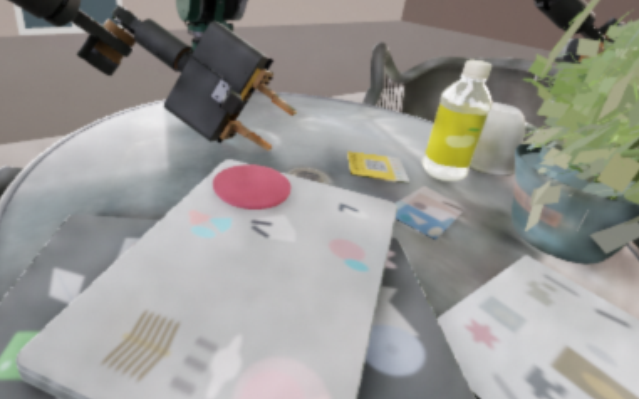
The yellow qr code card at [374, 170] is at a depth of 0.62 m.
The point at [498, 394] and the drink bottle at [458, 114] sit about 0.35 m from each other.
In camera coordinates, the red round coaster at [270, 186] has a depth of 0.43 m.
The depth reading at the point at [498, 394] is 0.35 m.
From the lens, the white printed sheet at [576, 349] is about 0.40 m away.
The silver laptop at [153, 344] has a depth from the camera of 0.26 m.
